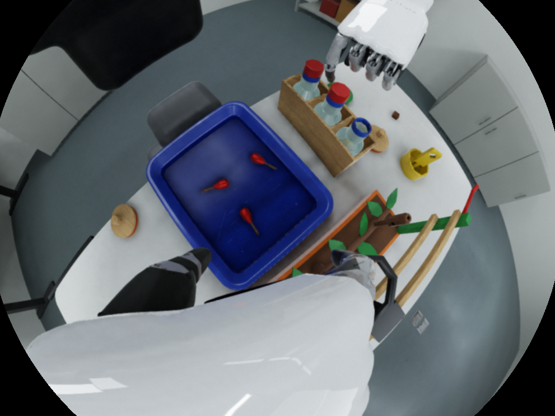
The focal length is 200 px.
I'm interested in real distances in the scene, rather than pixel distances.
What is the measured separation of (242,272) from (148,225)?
0.192 m

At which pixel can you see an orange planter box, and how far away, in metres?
(368, 215), 0.304 metres

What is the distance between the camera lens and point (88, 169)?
984mm

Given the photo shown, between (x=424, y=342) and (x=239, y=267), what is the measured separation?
67.36 inches

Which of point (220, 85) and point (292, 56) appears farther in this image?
point (292, 56)

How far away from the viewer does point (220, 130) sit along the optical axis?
13.71 inches

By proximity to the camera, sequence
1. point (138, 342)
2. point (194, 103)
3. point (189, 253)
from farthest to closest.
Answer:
point (194, 103), point (189, 253), point (138, 342)

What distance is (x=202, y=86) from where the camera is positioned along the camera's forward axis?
0.407m

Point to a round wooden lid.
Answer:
[126,222]

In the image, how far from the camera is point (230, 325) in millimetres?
30

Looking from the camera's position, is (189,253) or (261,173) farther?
(261,173)

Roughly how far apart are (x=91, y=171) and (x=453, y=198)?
6.364 feet

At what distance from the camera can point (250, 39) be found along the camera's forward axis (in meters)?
1.302

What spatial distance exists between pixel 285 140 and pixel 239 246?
20.9 centimetres

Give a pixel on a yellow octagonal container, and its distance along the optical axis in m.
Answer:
[409,164], 0.348 m

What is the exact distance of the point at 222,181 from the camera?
1.038ft

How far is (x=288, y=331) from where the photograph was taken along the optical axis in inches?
1.23

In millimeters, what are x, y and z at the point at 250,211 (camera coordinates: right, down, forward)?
(-46, 6, 329)

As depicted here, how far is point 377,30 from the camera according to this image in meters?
0.120

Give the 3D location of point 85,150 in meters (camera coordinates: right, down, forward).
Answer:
(-1.513, -0.446, 1.001)
